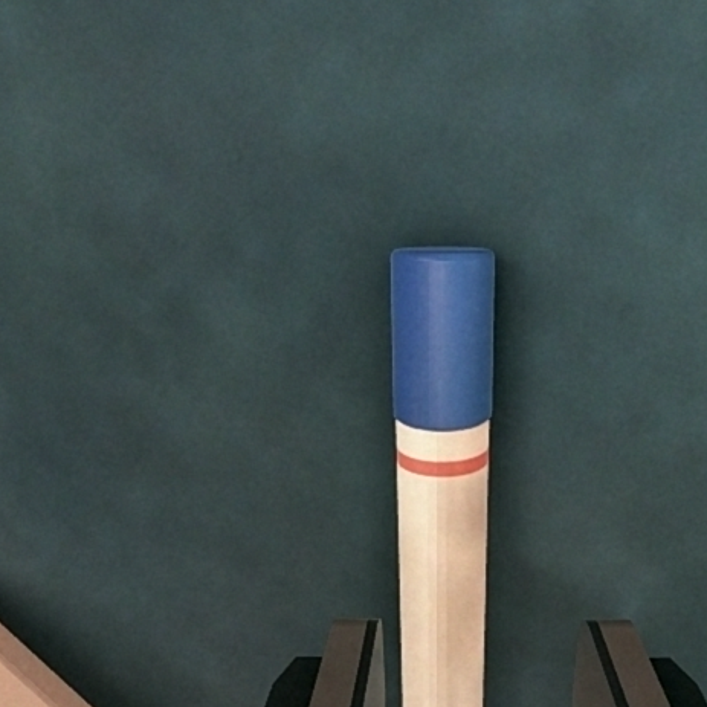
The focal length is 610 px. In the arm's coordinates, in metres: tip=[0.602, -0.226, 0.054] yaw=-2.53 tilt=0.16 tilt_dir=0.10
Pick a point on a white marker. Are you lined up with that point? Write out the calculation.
White marker: at (454, 661)
Going straight down, the gripper lands at: (500, 534)
Gap right in the image ≈ -0.008 m
Gap up in the image ≈ -0.020 m
Image right, in the arm's axes = (cos(yaw), sin(yaw)) = (cos(-2.53), sin(-2.53)) = (-0.819, -0.574)
Image up, in the arm's axes = (-sin(yaw), cos(yaw)) = (0.574, -0.819)
Move = gap right × image right + gap up × image up = -0.008 × (-0.819, -0.574) + (-0.020) × (0.574, -0.819) = (-0.005, 0.021) m
Target = tip + move = (0.602, -0.226) + (-0.005, 0.021) = (0.597, -0.205) m
Distance to move = √((-0.005)² + 0.021²) = 0.022 m
Lined up (within 0.02 m)? 0.022 ≥ 0.02, so no
